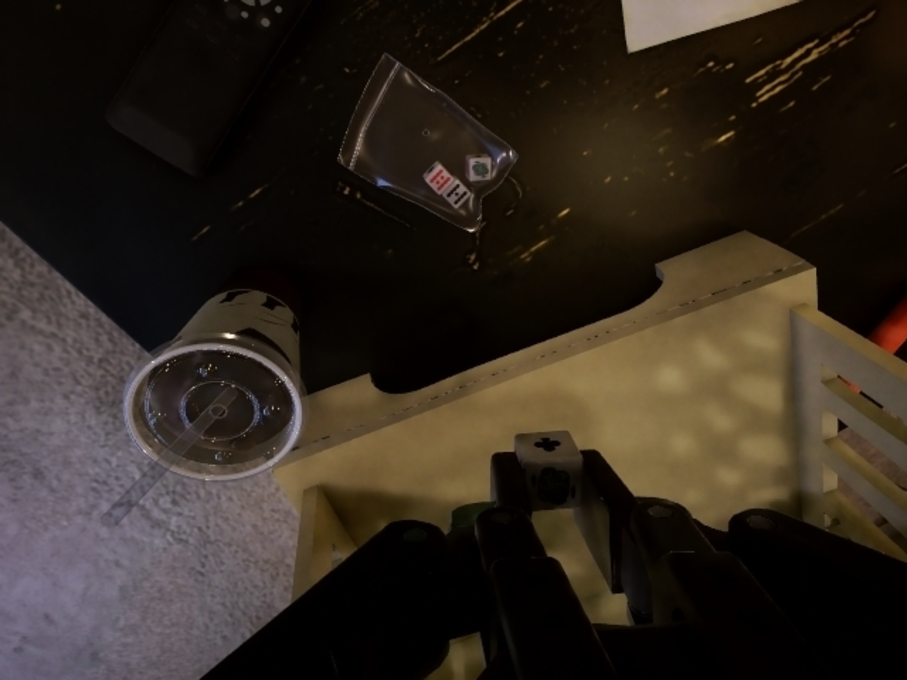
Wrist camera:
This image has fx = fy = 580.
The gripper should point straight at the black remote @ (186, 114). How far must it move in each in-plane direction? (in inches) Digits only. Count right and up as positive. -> (-7.3, +5.6)
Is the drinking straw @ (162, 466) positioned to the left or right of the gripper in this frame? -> left
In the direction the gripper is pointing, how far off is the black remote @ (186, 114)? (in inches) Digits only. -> 9.2
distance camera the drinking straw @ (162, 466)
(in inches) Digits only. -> 10.9
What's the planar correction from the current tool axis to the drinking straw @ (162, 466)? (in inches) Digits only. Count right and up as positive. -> (-6.3, -1.5)
